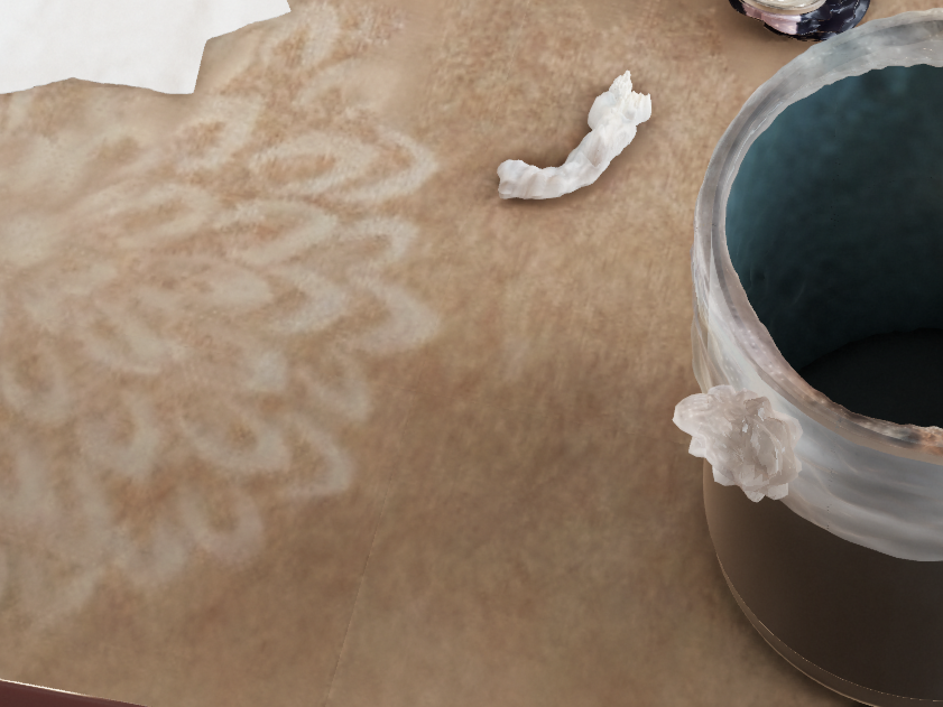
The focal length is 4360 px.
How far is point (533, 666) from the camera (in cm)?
211.7
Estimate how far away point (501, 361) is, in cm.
221.3
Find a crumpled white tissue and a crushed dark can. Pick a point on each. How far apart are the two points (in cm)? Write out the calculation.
Crumpled white tissue: pixel (518, 176), depth ≈ 226.0 cm
Crushed dark can: pixel (794, 3), depth ≈ 228.3 cm
Difference in the image plane ≈ 17.0 cm
Depth difference = 228.3 − 226.0 = 2.3 cm
Total distance = √(difference in the image plane² + depth difference²) = √(17.0² + 2.3²) = 17.2 cm
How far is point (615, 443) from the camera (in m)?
2.185
